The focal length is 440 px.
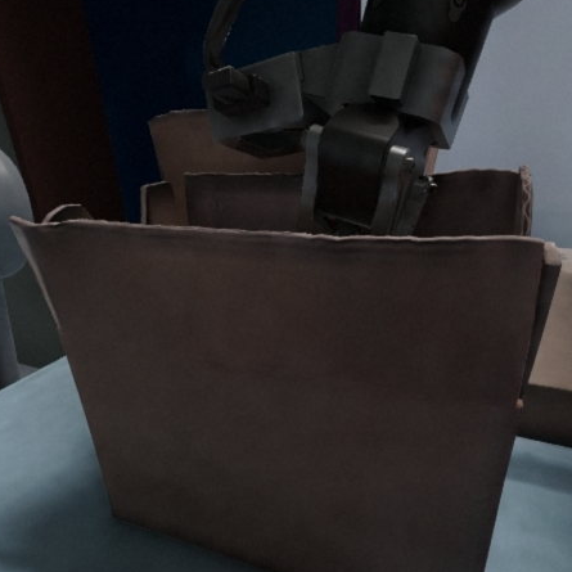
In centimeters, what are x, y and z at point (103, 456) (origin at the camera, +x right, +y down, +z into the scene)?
(-10.4, 9.9, 24.8)

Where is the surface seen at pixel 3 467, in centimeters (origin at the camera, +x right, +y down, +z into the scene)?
(-20.6, 13.4, 32.2)

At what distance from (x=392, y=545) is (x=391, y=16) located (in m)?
0.211

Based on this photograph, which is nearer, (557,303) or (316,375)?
(316,375)

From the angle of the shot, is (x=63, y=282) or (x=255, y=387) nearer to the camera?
(x=255, y=387)

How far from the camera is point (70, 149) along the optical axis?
52.95 inches

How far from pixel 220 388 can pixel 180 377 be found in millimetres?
21

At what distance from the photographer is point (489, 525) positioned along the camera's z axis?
15.4 centimetres

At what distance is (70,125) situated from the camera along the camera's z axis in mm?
1340

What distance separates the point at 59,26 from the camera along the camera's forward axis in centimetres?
129.6

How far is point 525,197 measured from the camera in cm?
18.9

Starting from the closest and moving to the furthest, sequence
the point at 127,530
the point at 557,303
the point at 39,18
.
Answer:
the point at 127,530 < the point at 557,303 < the point at 39,18

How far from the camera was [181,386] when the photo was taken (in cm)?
19.9

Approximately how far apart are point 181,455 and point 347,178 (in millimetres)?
157

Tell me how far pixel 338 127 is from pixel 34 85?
135.4cm

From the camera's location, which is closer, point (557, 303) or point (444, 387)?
point (444, 387)

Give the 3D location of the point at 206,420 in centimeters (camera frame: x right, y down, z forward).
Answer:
(-3.7, 6.4, 20.1)

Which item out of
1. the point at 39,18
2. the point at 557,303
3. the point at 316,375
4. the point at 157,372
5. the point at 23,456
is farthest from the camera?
the point at 39,18

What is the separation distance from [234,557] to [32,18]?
1.426m

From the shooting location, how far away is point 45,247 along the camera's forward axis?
19.9 cm

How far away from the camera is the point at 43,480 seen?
30.6 cm

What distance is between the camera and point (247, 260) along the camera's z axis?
160mm

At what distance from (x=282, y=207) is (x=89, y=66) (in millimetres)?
1372
